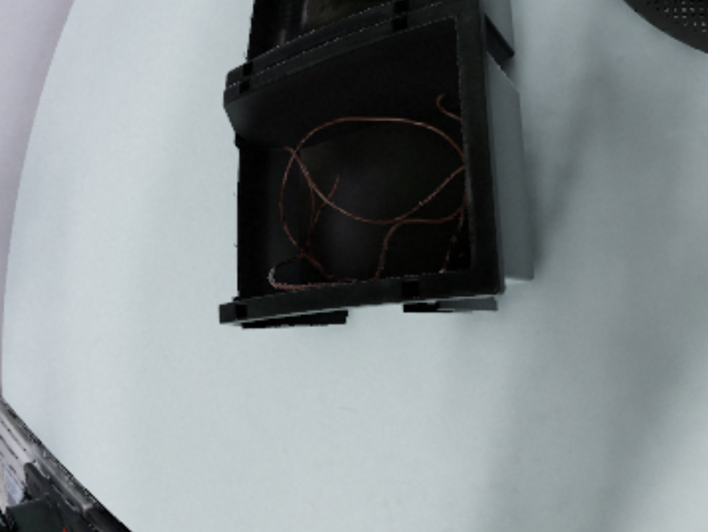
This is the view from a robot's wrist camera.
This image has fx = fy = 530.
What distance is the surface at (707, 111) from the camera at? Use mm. 203 millimeters.
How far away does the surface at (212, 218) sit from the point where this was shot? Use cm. 39 centimeters.
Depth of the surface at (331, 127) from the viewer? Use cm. 30 centimeters.
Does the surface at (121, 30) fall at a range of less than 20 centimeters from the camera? No.
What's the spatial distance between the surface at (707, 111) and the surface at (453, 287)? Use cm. 15 centimeters.
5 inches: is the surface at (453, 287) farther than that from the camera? Yes.
